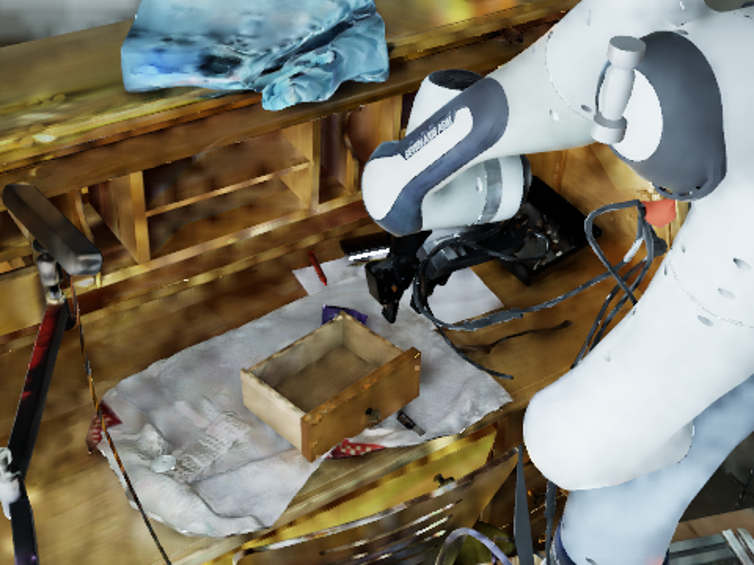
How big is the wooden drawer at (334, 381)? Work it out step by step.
True size ≈ 21.1 cm
Edges: (265, 422), (395, 347)
Size in pixels = √((395 - 265)² + (422 - 347)²) = 150 px
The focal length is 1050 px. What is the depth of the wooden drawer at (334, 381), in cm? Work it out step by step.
Distance = focal length × true size / size in pixels = 1050 × 21.1 / 150 = 147.7 cm
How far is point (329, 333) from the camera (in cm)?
154.2
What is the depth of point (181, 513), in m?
1.307
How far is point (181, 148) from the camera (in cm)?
133.1
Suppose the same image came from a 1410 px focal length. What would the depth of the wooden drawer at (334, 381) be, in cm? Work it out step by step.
Distance = focal length × true size / size in pixels = 1410 × 21.1 / 150 = 198.3 cm
